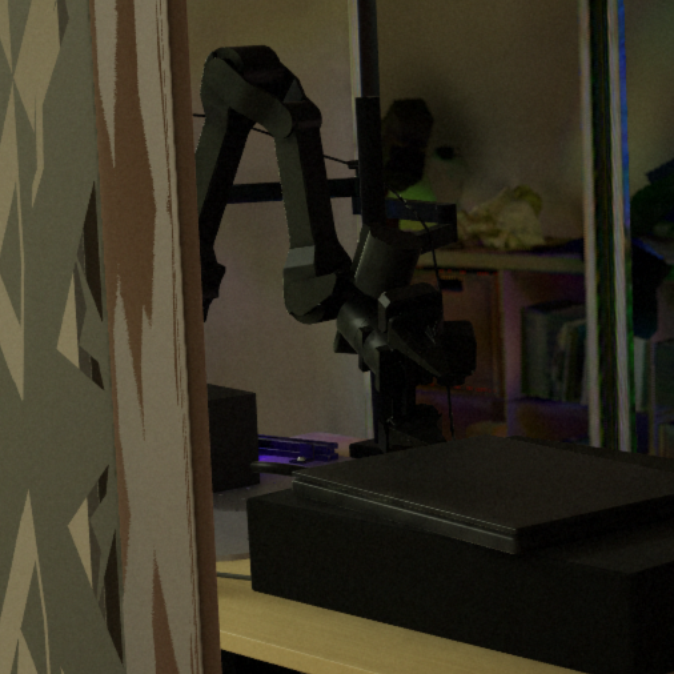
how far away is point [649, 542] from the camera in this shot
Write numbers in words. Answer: Six feet
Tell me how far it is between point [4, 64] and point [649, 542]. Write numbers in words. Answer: Three feet
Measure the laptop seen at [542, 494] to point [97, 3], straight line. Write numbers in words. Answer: Three feet
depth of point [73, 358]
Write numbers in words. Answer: Three feet
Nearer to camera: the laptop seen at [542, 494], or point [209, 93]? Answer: The laptop seen at [542, 494]
